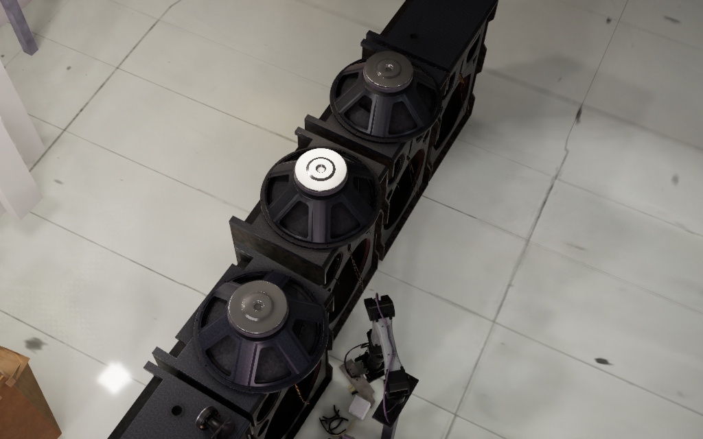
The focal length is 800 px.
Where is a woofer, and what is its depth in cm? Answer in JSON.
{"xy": [339, 199], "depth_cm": 289.0}
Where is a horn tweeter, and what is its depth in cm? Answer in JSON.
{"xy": [215, 424], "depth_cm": 251.1}
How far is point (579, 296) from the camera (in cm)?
380.3
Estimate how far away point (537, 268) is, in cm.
387.7
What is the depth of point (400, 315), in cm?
372.9
